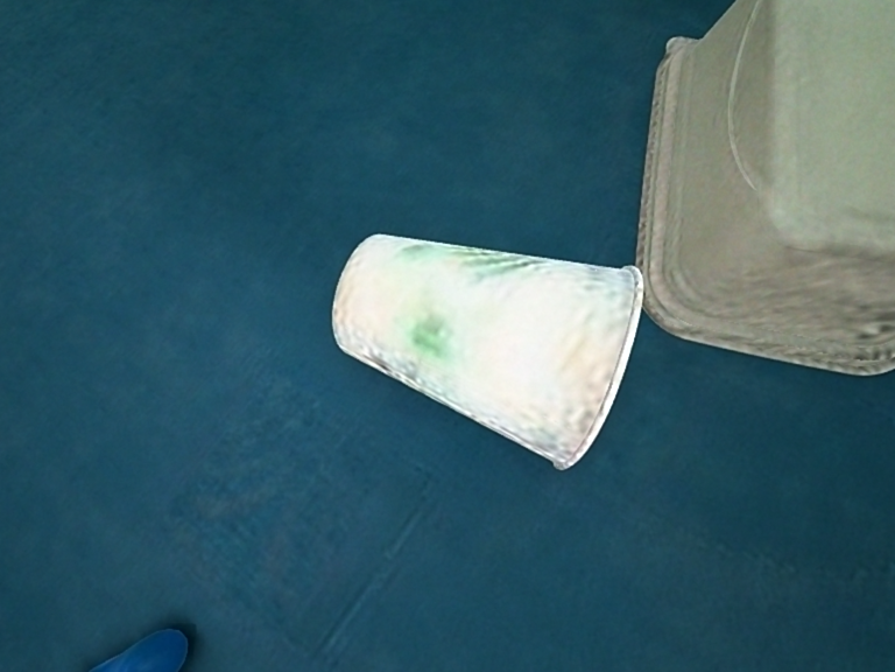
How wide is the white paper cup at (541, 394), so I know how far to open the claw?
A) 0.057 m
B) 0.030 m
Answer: A
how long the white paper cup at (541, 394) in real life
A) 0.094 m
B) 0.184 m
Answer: A
